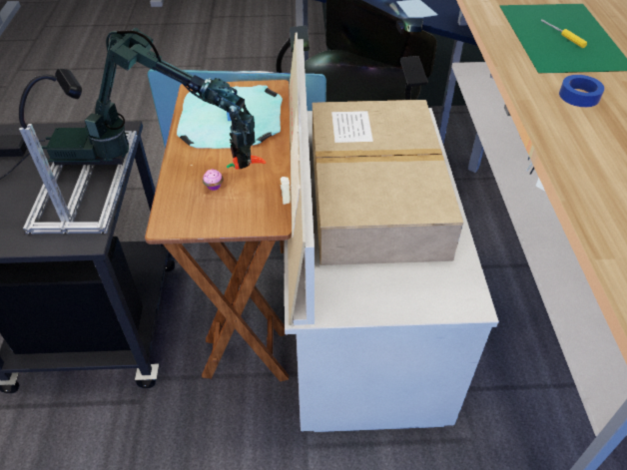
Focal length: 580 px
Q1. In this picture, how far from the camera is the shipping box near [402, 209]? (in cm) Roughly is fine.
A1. 135 cm

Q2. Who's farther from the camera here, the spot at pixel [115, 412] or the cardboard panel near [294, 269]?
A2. The spot at pixel [115, 412]

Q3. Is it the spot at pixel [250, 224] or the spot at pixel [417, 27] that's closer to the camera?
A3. The spot at pixel [250, 224]

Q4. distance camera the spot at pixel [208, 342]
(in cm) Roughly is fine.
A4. 194 cm

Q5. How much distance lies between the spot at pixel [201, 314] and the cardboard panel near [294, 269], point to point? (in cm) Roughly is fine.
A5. 88 cm

